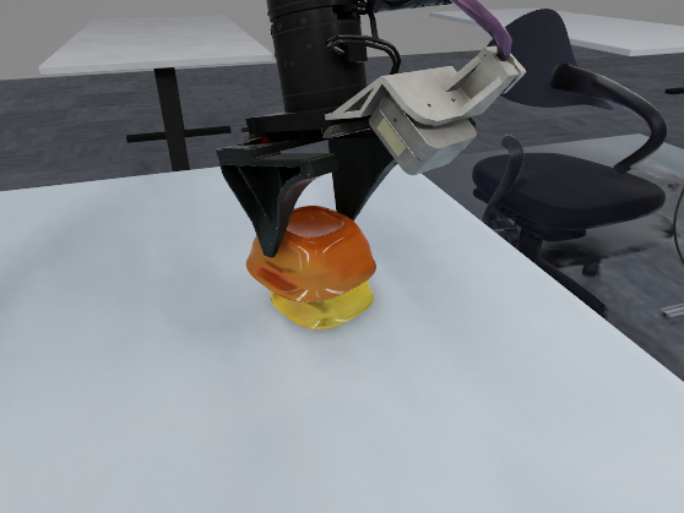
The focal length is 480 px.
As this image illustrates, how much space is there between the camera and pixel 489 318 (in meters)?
0.47

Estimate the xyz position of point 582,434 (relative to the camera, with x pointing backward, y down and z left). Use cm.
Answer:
(-36.0, 12.9, -17.5)

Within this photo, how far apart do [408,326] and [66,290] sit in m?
0.36

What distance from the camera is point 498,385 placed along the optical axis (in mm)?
400

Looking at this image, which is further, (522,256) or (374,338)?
(522,256)

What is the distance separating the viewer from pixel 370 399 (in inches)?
15.12

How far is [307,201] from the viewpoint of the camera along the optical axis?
27.37 inches

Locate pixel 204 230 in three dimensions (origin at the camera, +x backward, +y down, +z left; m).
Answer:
(-0.618, -0.033, 0.178)

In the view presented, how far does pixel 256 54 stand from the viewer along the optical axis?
1.78 meters

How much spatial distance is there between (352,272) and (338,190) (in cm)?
7.6

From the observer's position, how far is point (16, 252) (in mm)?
568

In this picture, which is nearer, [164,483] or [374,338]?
[164,483]

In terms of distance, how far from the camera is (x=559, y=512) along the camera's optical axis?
1.016ft

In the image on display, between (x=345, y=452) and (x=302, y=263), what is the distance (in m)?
0.14

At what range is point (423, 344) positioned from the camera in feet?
1.44

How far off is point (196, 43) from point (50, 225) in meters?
1.67

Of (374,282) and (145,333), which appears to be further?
(374,282)
